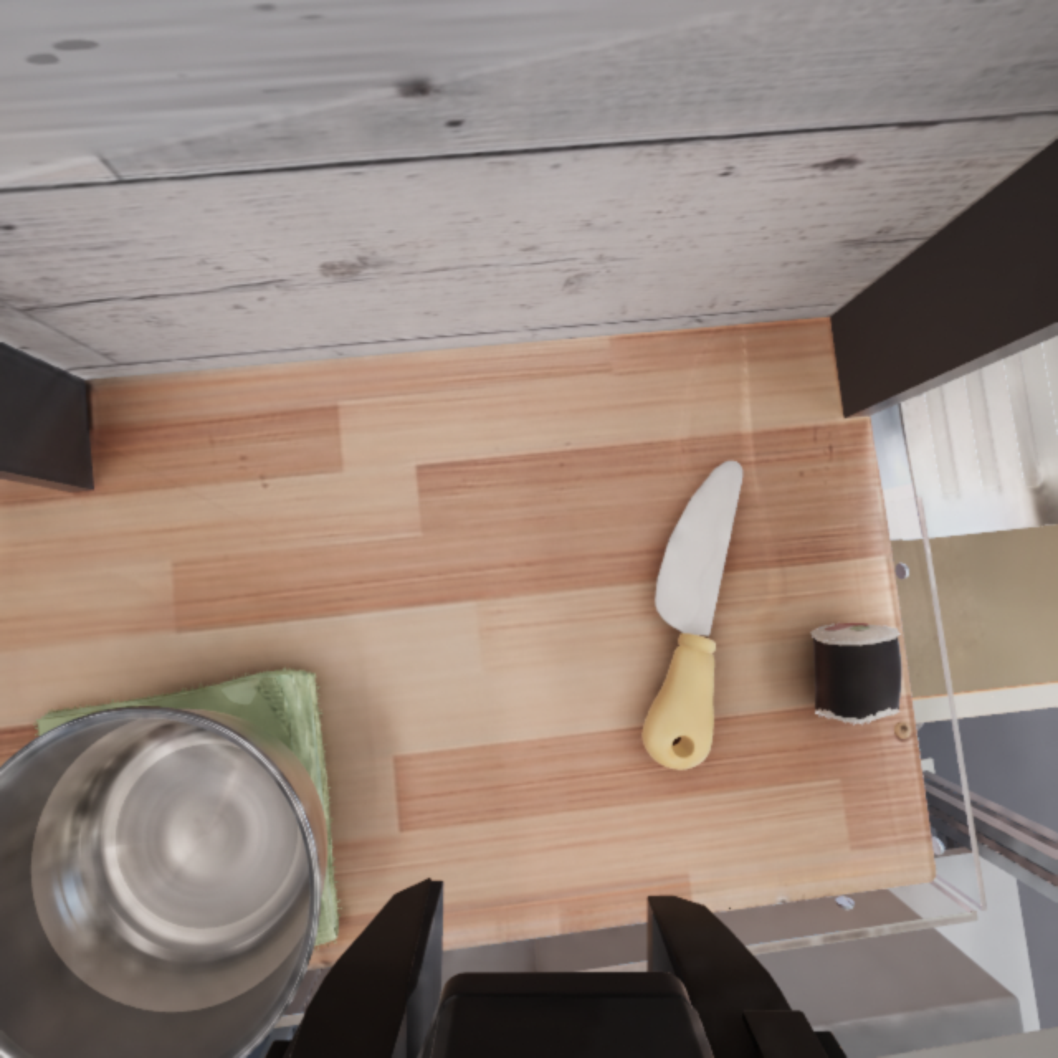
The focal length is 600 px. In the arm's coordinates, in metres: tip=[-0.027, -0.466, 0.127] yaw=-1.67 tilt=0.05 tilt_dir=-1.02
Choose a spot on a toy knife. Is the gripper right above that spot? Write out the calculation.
Toy knife: pixel (700, 541)
Where the gripper would land: (527, 760)
Gap right in the image ~ 0.072 m
Gap up in the image ~ 0.091 m
Image right, in the arm's axes = (cos(yaw), sin(yaw)) = (cos(-1.67), sin(-1.67)) = (-0.099, -0.995)
Image up, in the arm's axes = (-sin(yaw), cos(yaw)) = (0.995, -0.099)
Move = gap right * image right + gap up * image up = 0.072 * (-0.099, -0.995) + 0.091 * (0.995, -0.099) = (0.083, -0.081) m
New position = tip + move = (-0.027, -0.466) + (0.083, -0.081) = (0.056, -0.547) m
Length of the move = sqrt(0.083**2 + (-0.081)**2) = 0.116 m
Lined up (within 0.02 m)? 0.116 >= 0.02, so no
